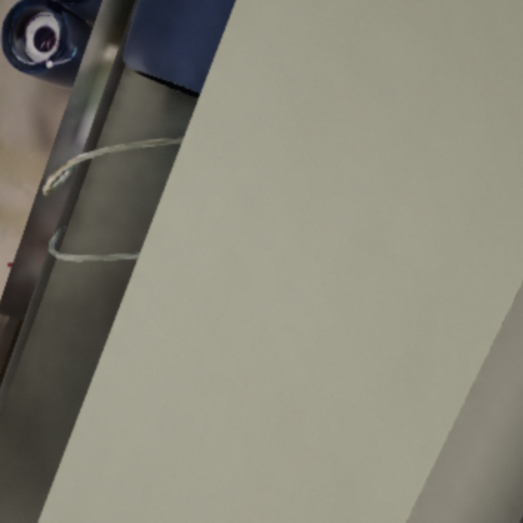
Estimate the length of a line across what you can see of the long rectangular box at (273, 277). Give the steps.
Real size ≈ 15.4 cm
Edge pixels: (148, 230), (486, 358)
Apparent size = √((486 - 148)² + (358 - 230)²) = 361 px
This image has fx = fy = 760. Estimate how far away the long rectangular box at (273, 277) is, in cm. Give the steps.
Distance = focal length · real size / apparent size = 760 · 15.4 / 361 = 32.4 cm
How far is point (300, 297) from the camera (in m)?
0.329
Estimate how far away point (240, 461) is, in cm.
34.3
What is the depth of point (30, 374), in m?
0.567
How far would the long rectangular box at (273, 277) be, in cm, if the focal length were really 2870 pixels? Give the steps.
Distance = focal length · real size / apparent size = 2870 · 15.4 / 361 = 122.4 cm
